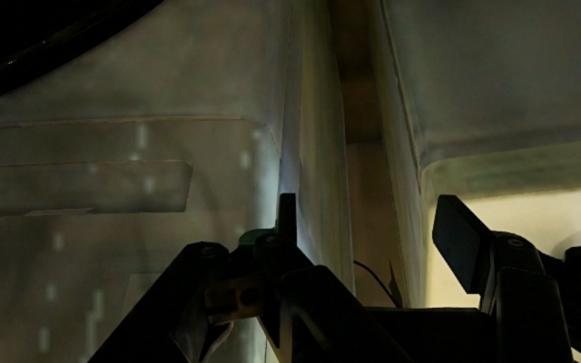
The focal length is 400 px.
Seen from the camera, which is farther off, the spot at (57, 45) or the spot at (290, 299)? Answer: spot at (57, 45)
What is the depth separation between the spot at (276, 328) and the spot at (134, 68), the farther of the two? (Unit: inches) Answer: 6.6
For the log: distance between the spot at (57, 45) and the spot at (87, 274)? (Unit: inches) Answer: 7.3
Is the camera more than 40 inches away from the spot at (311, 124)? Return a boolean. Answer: false
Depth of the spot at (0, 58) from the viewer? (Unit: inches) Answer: 11.1
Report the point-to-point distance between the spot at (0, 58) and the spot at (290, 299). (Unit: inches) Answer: 11.9
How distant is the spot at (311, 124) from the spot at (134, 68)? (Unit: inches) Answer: 9.1
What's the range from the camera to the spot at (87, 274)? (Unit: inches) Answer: 7.9
